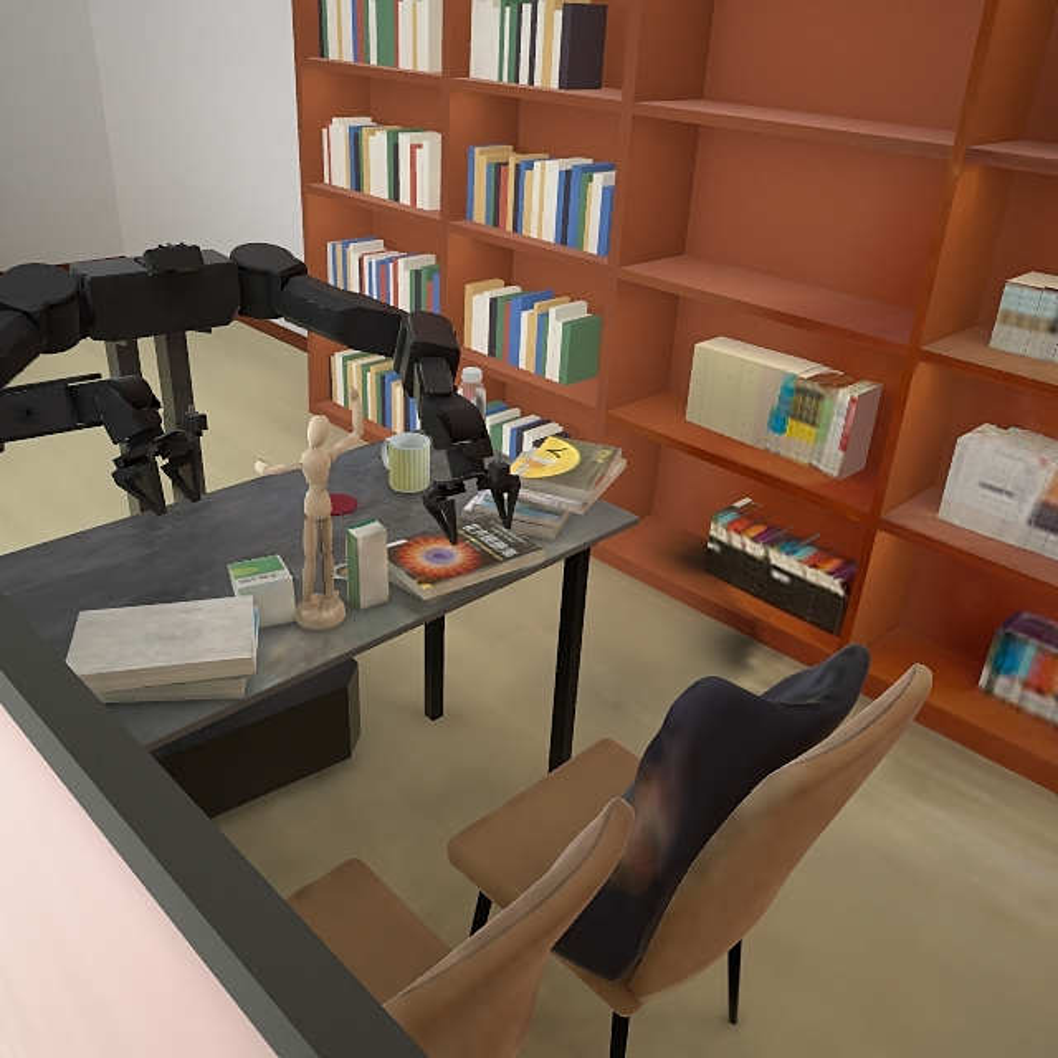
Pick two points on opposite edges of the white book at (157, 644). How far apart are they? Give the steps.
True size ≈ 23.4 cm
Edge pixels: (68, 653), (254, 636)
Apparent size = √((254 − 68)² + (653 − 636)²) = 187 px
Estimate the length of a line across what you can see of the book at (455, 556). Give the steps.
True size ≈ 23.9 cm
Edge pixels: (394, 575), (525, 536)
Apparent size = √((525 − 394)² + (575 − 536)²) = 137 px
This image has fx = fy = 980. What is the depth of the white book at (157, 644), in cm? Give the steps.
Depth = focal length × true size / apparent size = 980 × 23.4 / 187 = 122.6 cm
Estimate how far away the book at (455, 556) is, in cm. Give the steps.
Depth = focal length × true size / apparent size = 980 × 23.9 / 137 = 171.0 cm
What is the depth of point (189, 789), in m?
2.028
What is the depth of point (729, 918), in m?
1.292
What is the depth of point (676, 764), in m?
1.189
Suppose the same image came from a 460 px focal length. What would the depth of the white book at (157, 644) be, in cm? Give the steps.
Depth = focal length × true size / apparent size = 460 × 23.4 / 187 = 57.6 cm
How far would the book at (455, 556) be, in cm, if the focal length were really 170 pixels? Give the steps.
Depth = focal length × true size / apparent size = 170 × 23.9 / 137 = 29.7 cm
